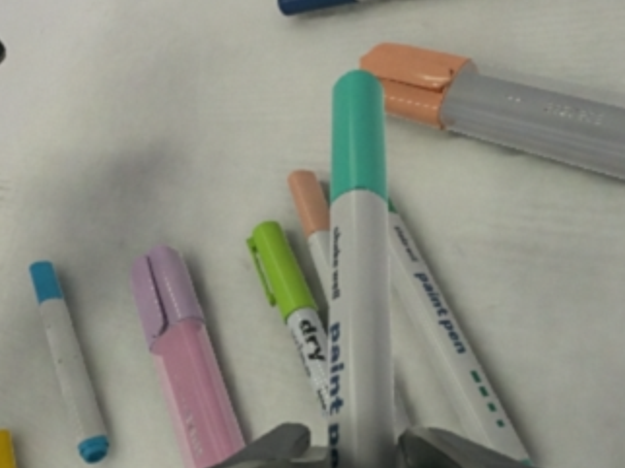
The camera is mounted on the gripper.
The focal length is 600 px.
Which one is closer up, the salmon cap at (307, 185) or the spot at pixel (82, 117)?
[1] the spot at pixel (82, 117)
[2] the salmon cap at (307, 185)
2
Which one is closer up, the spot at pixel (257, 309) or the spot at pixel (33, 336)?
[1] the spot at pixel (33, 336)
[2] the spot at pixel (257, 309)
2
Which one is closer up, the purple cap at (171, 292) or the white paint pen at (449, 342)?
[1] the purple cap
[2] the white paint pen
2
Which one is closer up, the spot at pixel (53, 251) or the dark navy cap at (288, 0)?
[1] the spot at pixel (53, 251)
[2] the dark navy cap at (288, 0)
2
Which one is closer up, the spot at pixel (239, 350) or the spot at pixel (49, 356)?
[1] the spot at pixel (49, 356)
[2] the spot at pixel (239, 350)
2
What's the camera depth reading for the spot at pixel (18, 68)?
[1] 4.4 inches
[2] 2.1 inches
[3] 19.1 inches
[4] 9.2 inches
3
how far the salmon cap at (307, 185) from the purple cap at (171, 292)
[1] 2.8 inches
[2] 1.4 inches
1
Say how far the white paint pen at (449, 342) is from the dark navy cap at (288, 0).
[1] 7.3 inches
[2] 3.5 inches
1
